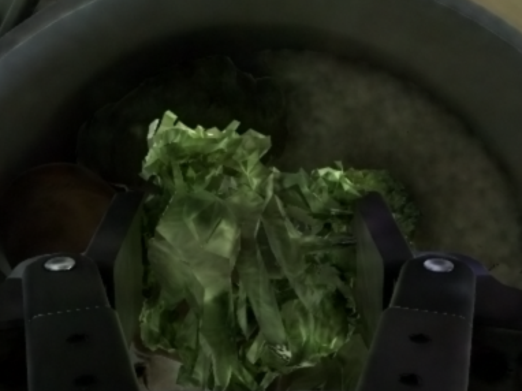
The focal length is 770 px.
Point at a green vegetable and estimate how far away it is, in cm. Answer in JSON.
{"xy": [219, 172], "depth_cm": 16.8}
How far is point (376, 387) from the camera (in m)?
0.09
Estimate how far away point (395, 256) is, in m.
0.13
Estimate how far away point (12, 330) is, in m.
0.12
